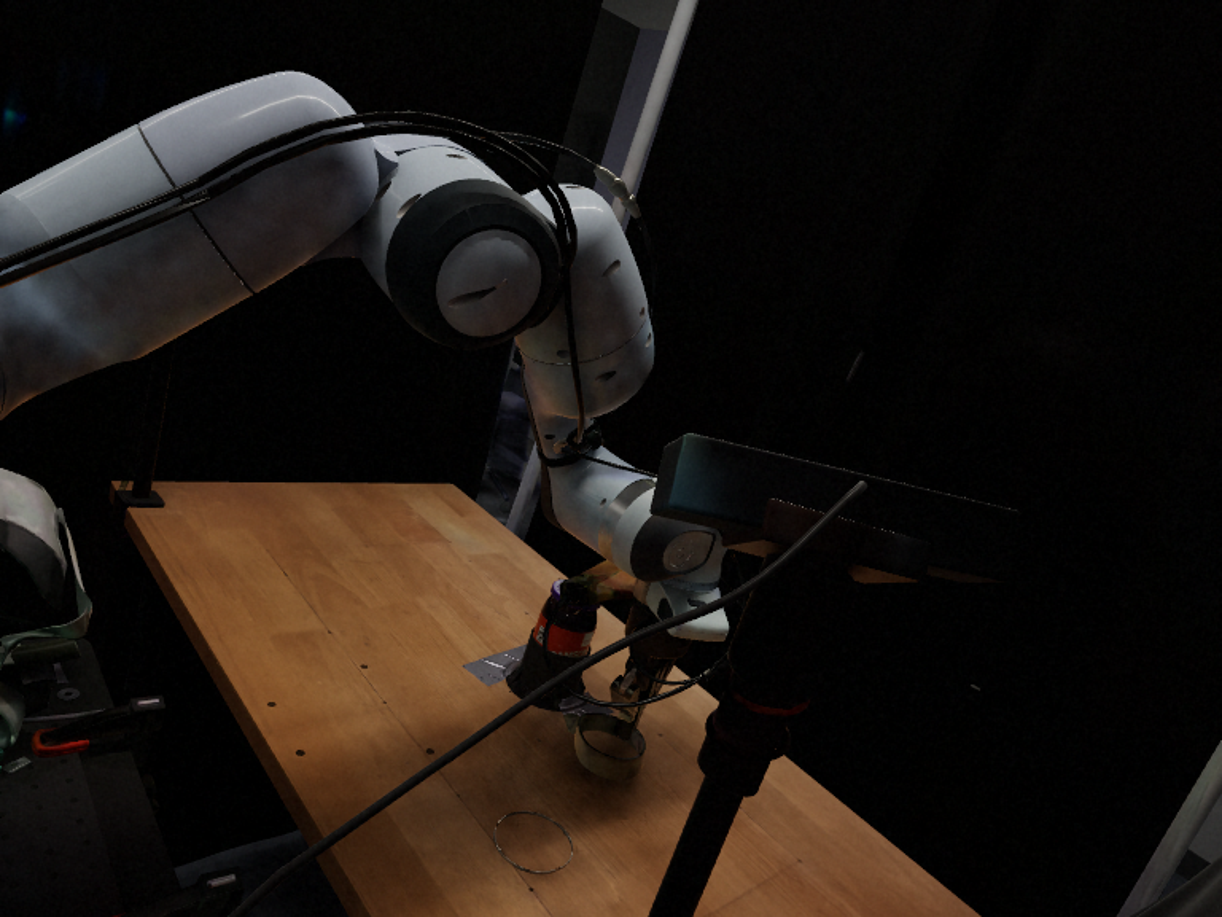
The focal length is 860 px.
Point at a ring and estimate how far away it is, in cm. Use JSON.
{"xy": [602, 769], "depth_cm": 93.8}
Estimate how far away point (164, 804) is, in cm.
160.4
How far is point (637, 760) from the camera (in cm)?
95.3
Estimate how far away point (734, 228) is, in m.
1.470
